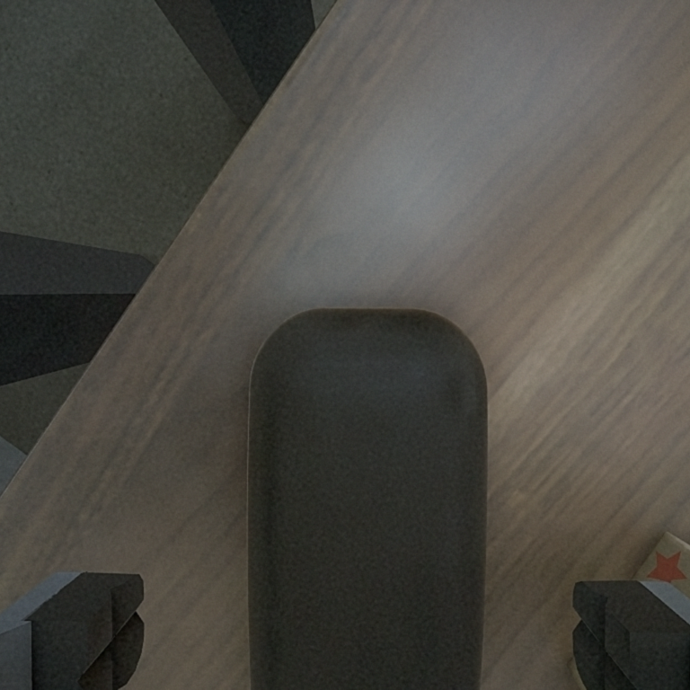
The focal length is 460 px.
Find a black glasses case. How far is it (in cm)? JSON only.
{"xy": [400, 395], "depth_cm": 10.7}
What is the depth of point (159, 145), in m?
0.979
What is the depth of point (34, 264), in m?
0.584
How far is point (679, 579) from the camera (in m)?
0.134
